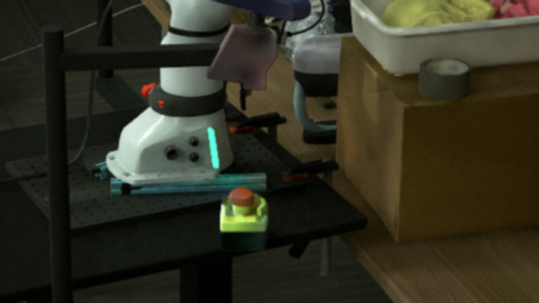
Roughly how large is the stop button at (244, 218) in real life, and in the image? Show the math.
Physical size ≈ 10.3 cm
Endpoints: (244, 188), (244, 251)
Size in pixels = 251 - 188 = 63 px
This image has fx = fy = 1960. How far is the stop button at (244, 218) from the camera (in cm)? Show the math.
Distance = focal length × physical size / size in pixels = 1960 × 10.3 / 63 = 320.4 cm
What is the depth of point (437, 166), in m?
3.410
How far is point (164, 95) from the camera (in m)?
3.396
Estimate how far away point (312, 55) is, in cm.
375.9
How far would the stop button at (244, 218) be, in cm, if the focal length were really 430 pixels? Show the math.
Distance = focal length × physical size / size in pixels = 430 × 10.3 / 63 = 70.3 cm
